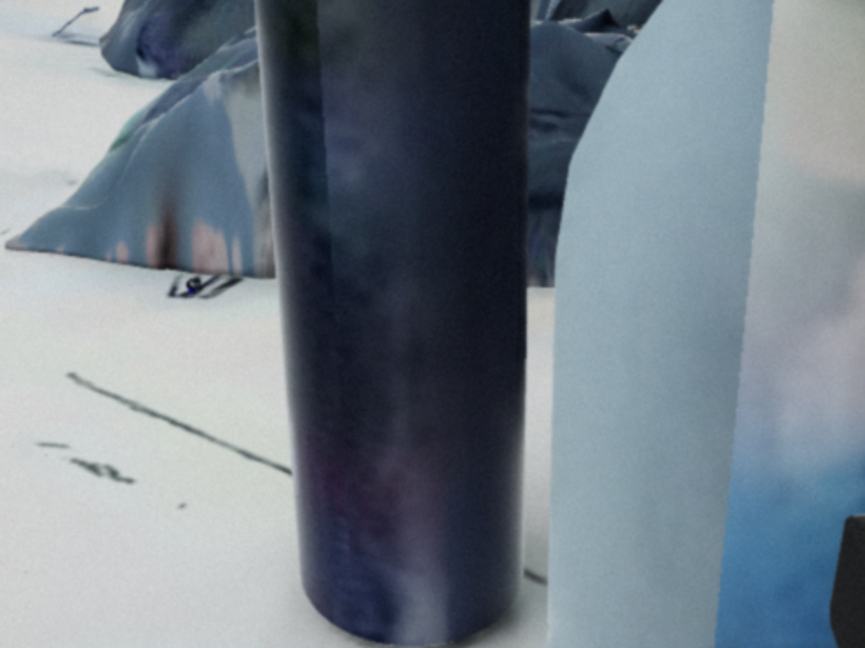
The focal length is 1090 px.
The axial distance from the jaws to the point at 714,640 is 0.057 m.
The fingertips lie closer to one of the dark flask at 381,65 and the point at 701,115: the point at 701,115.
The sideways and vertical offset from the gripper's axis to the point at 721,182 is 0.053 m to the right and 0.015 m up.
The horizontal offset in the image from the tool tip to the point at 714,640 is 0.061 m to the right.
The along-axis distance from the fingertips to the point at 721,182 works out to 0.070 m.
